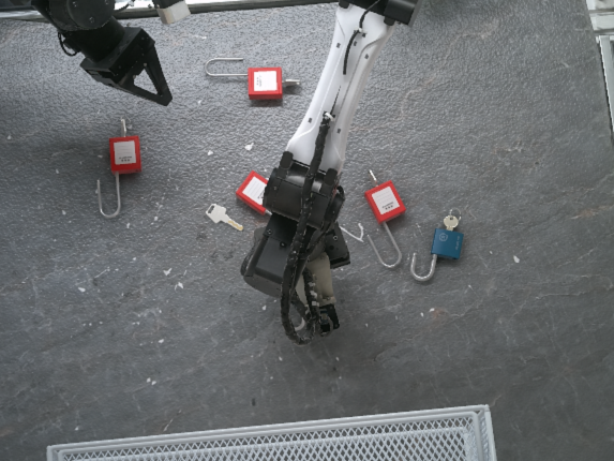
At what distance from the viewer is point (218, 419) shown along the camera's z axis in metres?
1.77

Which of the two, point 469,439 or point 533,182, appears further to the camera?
point 533,182

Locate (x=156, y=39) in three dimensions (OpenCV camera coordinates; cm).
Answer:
(-20.2, -25.8, 189.1)

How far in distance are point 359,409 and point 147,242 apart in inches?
13.76

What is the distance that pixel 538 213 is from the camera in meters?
1.85

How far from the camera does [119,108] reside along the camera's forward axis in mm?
1867

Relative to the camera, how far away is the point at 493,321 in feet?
5.94

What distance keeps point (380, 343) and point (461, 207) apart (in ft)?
0.69

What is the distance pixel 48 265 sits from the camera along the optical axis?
1.81 m

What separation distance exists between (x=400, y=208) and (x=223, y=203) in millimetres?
232

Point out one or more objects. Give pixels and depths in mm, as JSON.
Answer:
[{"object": "blue padlock", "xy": [442, 243], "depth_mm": 1817}, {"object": "red padlock", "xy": [265, 77], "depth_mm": 1859}]

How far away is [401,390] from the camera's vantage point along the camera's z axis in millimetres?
1785

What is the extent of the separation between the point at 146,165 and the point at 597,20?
65.1 centimetres

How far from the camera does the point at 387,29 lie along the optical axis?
1.50 meters

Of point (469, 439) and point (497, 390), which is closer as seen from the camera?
point (469, 439)

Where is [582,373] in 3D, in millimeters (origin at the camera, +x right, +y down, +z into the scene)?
(354, 184, 1796)

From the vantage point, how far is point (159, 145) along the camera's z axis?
73.06 inches

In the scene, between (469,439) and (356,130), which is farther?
(356,130)
